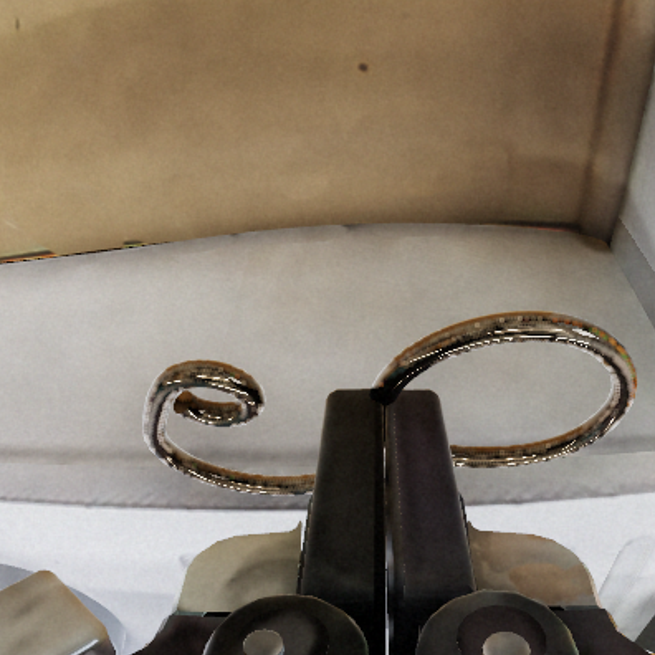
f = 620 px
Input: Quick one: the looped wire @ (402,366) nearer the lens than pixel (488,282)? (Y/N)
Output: Y
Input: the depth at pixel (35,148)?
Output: 164 mm
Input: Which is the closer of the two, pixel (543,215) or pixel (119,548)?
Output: pixel (119,548)
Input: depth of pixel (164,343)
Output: 152 mm
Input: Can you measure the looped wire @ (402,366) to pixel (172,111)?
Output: 121 mm
